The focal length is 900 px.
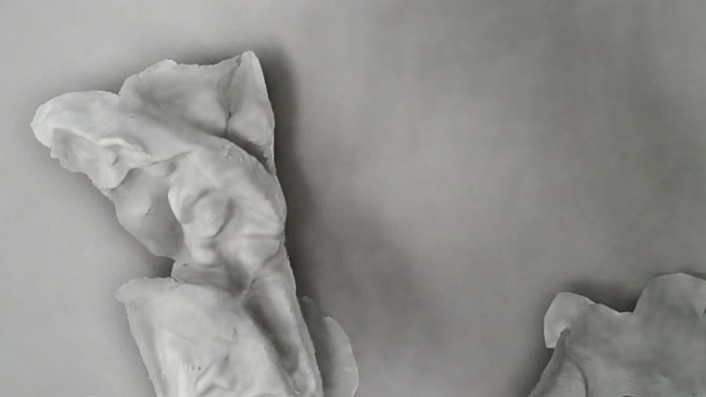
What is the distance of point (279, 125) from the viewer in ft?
0.67

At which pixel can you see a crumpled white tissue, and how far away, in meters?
[209, 164], 0.170 meters

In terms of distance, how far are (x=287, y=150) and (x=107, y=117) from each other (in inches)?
1.82

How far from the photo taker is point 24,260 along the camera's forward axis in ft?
0.69

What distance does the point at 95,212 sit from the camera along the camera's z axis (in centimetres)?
20.8

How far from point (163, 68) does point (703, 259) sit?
12.9 cm

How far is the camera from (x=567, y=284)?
0.21 metres

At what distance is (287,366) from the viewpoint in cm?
19.6

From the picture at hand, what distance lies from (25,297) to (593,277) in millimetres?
133

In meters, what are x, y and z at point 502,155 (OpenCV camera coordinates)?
(0.034, -0.010, 0.204)

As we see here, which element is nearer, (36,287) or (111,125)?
(111,125)

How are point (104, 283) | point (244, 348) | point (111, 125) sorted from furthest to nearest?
point (104, 283), point (244, 348), point (111, 125)

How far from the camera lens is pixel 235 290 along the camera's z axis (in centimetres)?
19.6

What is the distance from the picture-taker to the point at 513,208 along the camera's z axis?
0.21m

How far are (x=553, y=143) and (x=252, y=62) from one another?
71 millimetres

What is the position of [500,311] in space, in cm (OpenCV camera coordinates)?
(3.5, 2.7, 21.2)

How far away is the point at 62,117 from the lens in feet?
0.56
